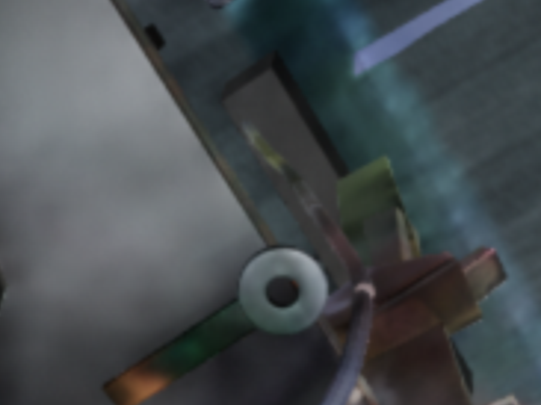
The point at (447, 110) vs the point at (303, 385): how much deeper into the scene is the first? In centimeters, please. Answer in a sentence. Answer: The difference in camera distance, the point at (447, 110) minus the point at (303, 385), is 83.3 cm.
How much farther than the spanner at (164, 365) is the point at (314, 146) from the camera? In centimeters, please. Answer in a sentence. Answer: Compared with the spanner at (164, 365), the point at (314, 146) is farther from the lens by 75.2 cm.
Which is the more distant of the point at (175, 19) and the point at (99, 288)? Answer in a sentence. Answer: Comparing the point at (99, 288) and the point at (175, 19), the more distant object is the point at (175, 19).
